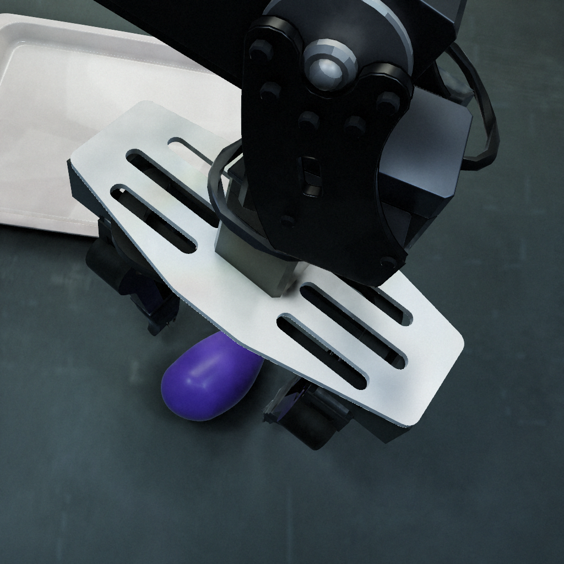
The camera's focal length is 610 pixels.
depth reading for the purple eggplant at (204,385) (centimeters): 28
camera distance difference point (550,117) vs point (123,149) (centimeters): 23
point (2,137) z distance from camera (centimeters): 36
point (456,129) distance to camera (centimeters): 14
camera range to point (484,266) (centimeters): 38
